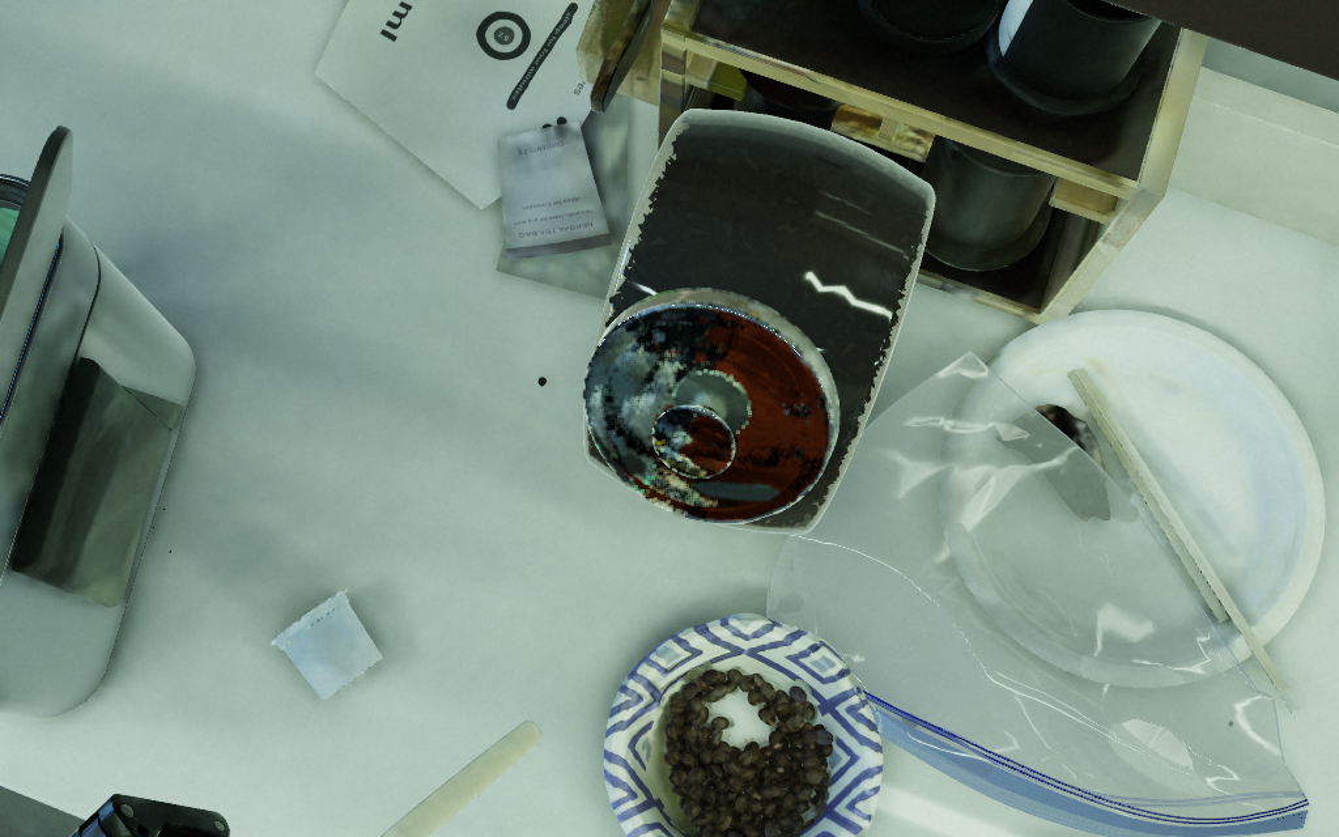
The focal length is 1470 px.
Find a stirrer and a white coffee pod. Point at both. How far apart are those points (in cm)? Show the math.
Stirrer: pixel (1156, 509), depth ≈ 87.4 cm
White coffee pod: pixel (341, 641), depth ≈ 81.4 cm
Offset across the image ≈ 47.5 cm
Depth offset = 87.4 - 81.4 = 6.0 cm
Straight-line distance = √(offset across the image² + depth offset²) = √(47.5² + 6.0²) = 47.9 cm
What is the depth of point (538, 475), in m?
0.882
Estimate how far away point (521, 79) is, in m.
0.941
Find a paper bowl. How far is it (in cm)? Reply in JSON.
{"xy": [633, 791], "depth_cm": 80.4}
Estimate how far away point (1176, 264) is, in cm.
92.8
